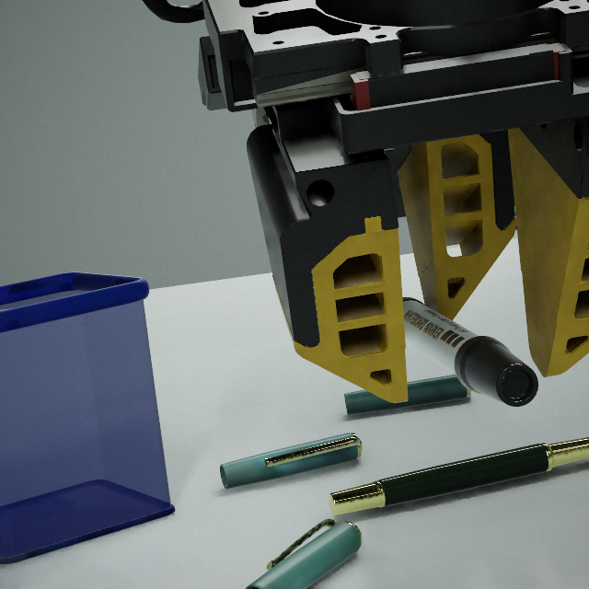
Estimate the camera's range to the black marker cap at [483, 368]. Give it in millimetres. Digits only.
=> 360
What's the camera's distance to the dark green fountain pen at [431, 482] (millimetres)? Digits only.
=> 609
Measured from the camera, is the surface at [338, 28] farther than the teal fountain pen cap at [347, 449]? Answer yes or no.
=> No
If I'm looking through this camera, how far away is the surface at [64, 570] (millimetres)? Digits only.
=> 591
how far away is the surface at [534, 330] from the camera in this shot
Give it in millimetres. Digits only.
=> 383
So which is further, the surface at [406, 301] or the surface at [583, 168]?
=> surface at [406, 301]
